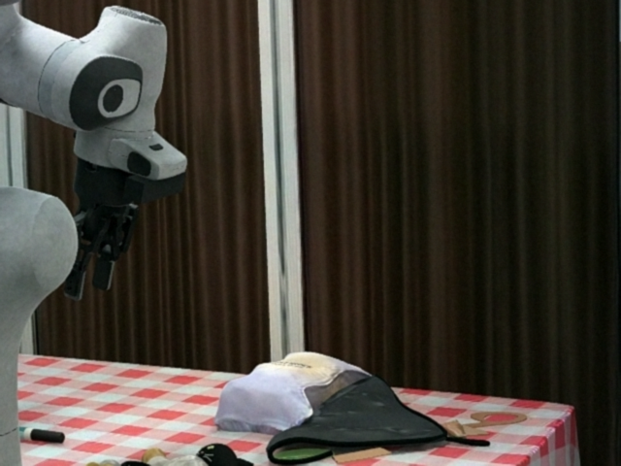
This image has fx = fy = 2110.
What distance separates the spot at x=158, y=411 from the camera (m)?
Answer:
2.77 meters
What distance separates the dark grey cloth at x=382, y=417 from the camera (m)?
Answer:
2.68 meters
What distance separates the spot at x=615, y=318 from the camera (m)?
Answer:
3.02 meters
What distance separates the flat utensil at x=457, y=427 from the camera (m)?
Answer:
2.63 meters
